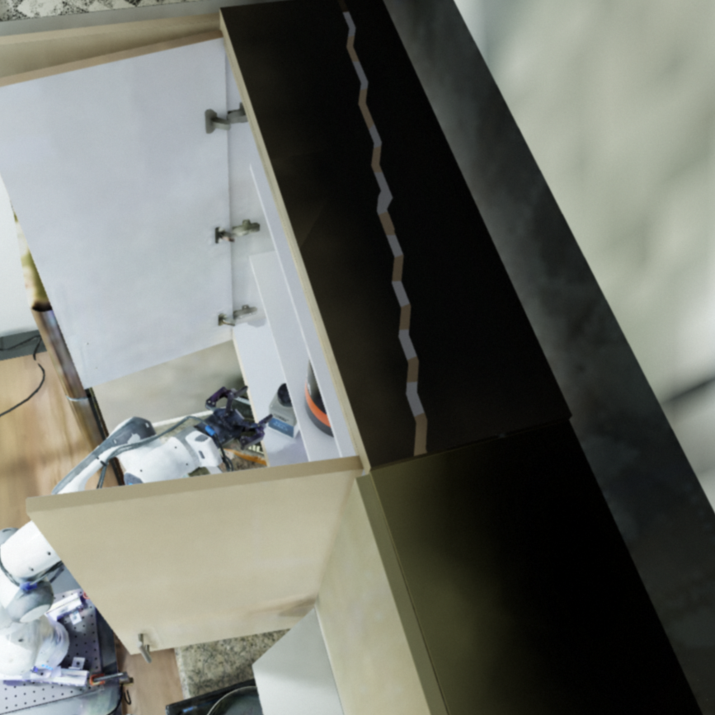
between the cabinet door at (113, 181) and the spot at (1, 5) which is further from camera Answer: spot at (1, 5)
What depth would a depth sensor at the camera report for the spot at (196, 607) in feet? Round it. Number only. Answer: 5
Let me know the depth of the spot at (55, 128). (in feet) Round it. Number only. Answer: 5
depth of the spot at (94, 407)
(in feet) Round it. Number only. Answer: 8
